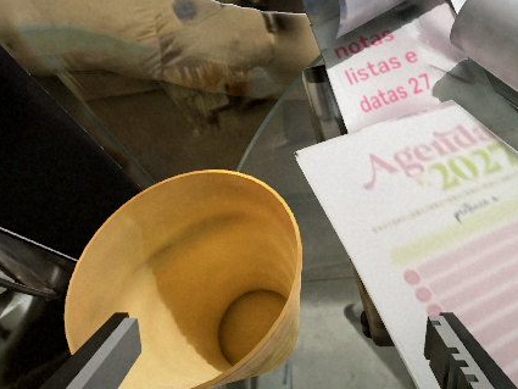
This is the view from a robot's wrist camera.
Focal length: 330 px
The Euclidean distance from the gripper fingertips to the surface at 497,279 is 12.4 centimetres.
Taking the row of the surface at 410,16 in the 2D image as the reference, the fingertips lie below it.
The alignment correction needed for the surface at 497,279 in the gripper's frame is 10.1 centimetres to the right and 2.2 centimetres down.
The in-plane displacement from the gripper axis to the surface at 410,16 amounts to 10.2 centimetres to the right and 13.9 centimetres up.
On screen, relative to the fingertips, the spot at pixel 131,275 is higher.
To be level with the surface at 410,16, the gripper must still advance 24.4 centimetres.
